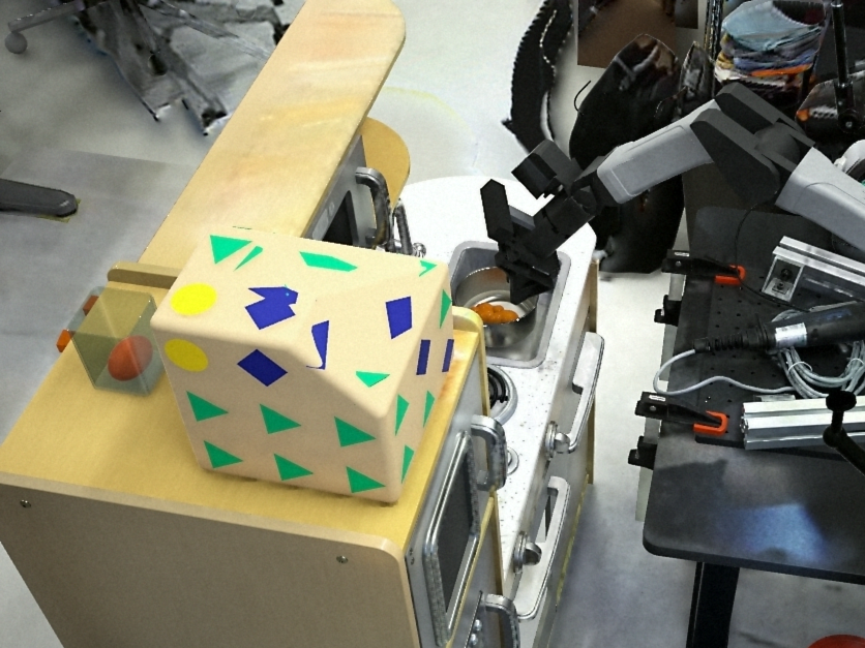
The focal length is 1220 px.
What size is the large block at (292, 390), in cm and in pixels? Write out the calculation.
True size ≈ 20.6 cm
Opposite edges: (276, 482), (319, 240)
Apparent size = sqrt((319 - 276)^2 + (482 - 240)^2) = 246 px
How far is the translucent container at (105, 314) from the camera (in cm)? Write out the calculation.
True size ≈ 9.5 cm
Opposite edges: (109, 391), (123, 289)
Apparent size = sqrt((123 - 109)^2 + (391 - 289)^2) = 103 px
Distance from the camera = focal length * true size / apparent size = 1220 * 9.5 / 103 = 112.5 cm
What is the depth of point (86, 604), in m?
1.159
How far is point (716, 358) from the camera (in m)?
1.529
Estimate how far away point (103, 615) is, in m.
1.169
